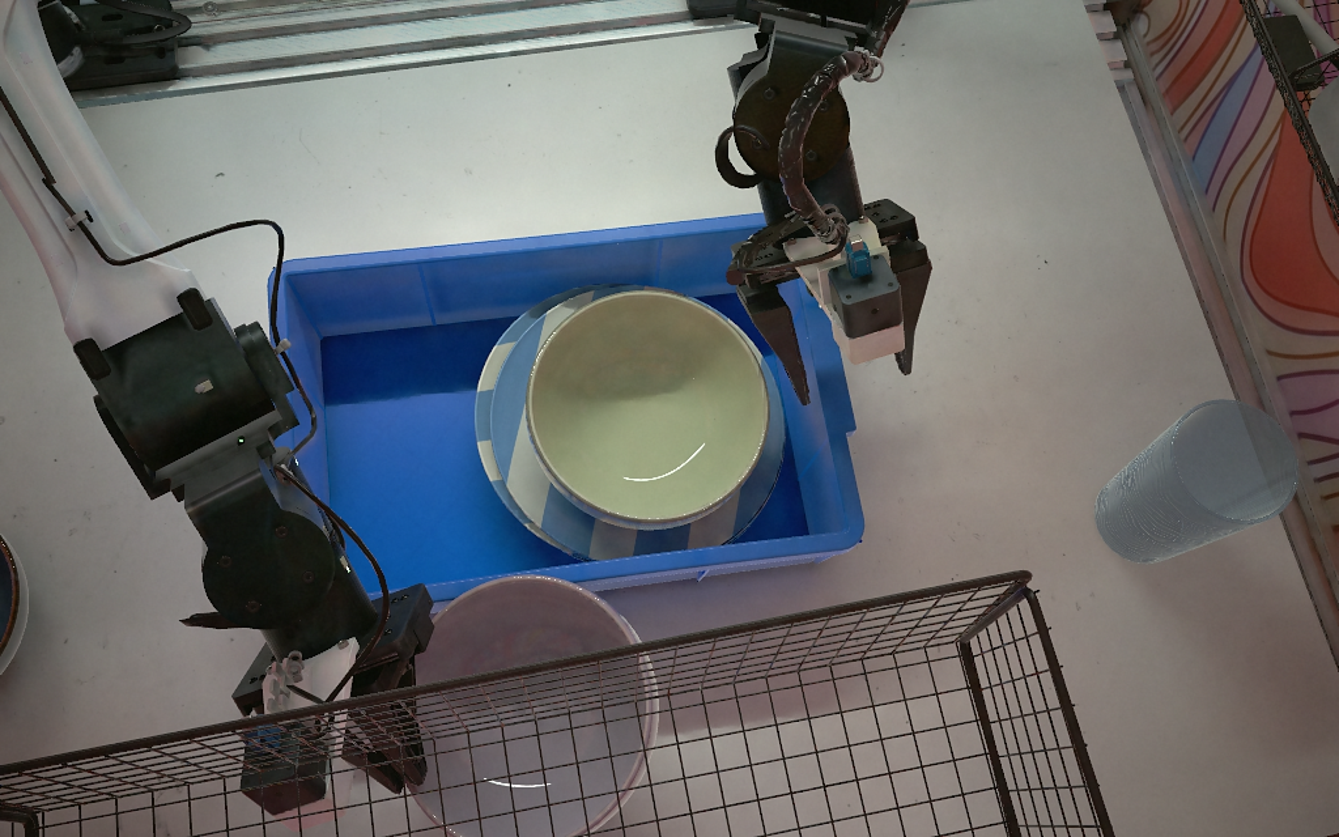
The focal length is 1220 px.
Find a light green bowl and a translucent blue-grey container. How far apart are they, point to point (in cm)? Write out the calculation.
Light green bowl: at (633, 390), depth ≈ 83.8 cm
Translucent blue-grey container: at (1172, 512), depth ≈ 77.9 cm
Gap across the image ≈ 35.3 cm
Depth gap = 83.8 - 77.9 = 5.9 cm
Distance = √(gap across the image² + depth gap²) = √(35.3² + 5.9²) = 35.8 cm
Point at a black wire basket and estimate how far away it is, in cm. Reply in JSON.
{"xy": [1015, 593], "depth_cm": 40.9}
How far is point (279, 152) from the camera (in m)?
0.94
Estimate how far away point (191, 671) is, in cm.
80.9
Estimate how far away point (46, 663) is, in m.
0.80
